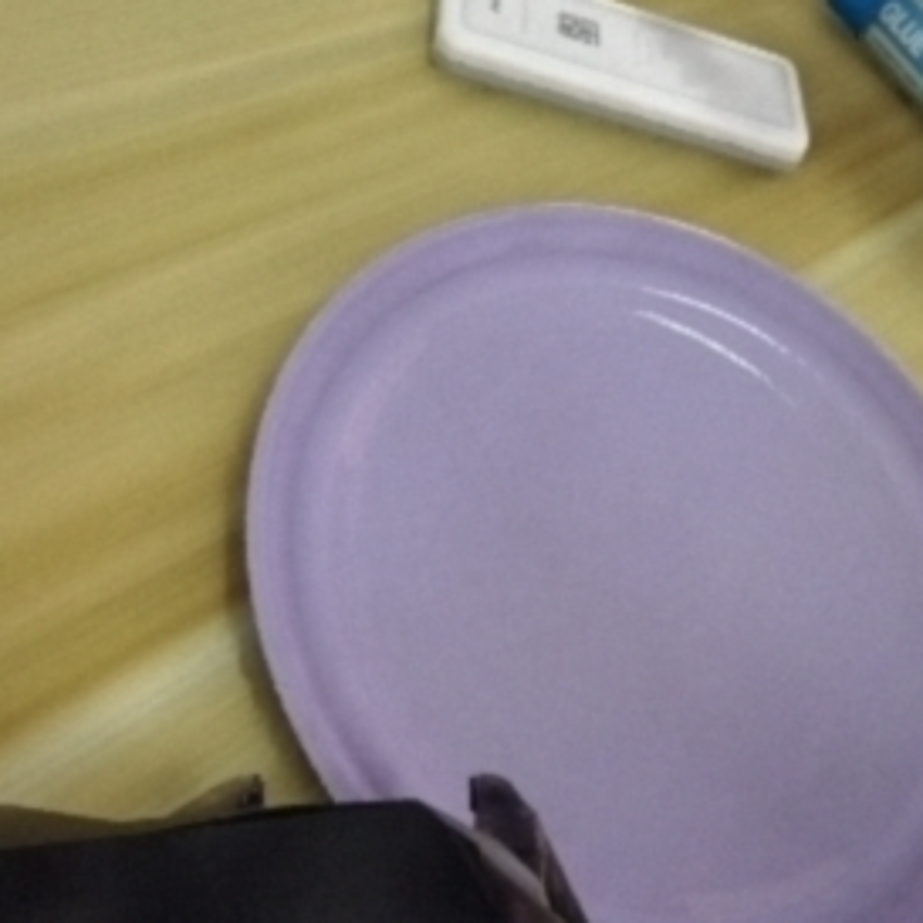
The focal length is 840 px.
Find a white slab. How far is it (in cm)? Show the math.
Pixel: (603, 79)
Edges: (436, 9), (804, 118)
Size in pixels = √((804 − 436)² + (118 − 9)²) = 384 px
True size ≈ 13.0 cm
Distance = focal length × true size / size in pixels = 840 × 13.0 / 384 = 28.4 cm
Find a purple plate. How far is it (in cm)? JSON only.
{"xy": [846, 657], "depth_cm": 21.6}
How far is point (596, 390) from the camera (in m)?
0.227
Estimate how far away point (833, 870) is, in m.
0.185
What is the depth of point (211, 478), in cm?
19.0
